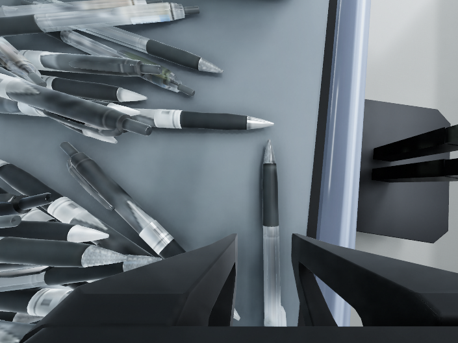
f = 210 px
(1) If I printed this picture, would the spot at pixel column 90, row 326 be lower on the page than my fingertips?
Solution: Yes.
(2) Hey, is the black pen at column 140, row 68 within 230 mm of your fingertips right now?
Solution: yes
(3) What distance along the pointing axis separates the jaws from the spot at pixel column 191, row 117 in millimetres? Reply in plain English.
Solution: That'd be 27 mm.
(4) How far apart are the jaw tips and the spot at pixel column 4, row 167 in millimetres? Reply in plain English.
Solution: The fingertips are 153 mm from the spot at pixel column 4, row 167.
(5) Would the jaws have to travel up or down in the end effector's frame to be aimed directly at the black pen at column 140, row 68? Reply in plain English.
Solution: In the end effector's frame, the vertical direction toward the black pen at column 140, row 68 is up.
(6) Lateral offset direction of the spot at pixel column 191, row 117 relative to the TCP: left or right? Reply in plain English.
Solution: That's left.
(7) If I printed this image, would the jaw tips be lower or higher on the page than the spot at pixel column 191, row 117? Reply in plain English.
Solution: The jaw tips are lower in the image.
